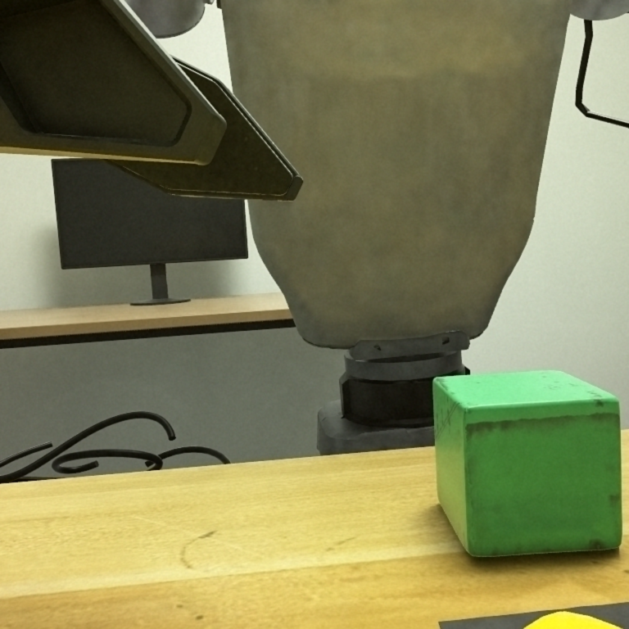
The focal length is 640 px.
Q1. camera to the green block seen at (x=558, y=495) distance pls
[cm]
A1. Approx. 16.3 cm

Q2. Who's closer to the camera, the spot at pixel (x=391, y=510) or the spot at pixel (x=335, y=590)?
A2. The spot at pixel (x=335, y=590)

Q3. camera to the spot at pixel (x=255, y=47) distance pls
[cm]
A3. Approx. 35.9 cm

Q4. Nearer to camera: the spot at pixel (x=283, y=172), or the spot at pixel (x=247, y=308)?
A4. The spot at pixel (x=283, y=172)

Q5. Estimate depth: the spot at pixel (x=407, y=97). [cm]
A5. Approx. 35.8 cm

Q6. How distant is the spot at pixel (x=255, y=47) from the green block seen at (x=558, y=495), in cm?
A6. Approx. 29.2 cm

